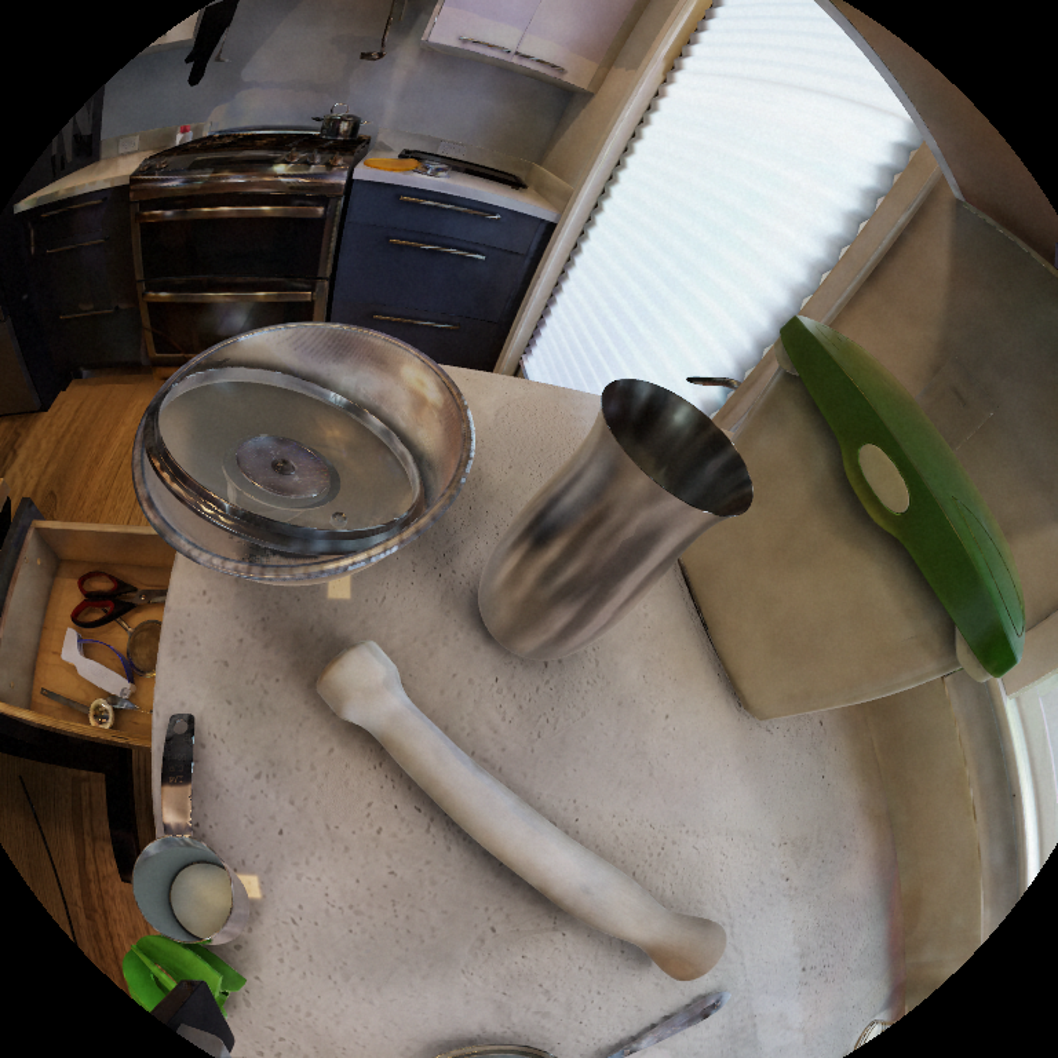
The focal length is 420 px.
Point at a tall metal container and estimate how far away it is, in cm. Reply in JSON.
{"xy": [683, 471], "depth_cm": 20.2}
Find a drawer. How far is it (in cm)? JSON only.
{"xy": [481, 227], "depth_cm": 116.7}
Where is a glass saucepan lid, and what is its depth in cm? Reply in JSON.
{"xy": [292, 480], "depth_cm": 21.3}
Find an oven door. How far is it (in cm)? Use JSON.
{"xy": [292, 232], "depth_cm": 93.9}
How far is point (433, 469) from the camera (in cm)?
26.3
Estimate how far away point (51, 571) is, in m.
0.329
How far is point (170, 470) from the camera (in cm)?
13.4
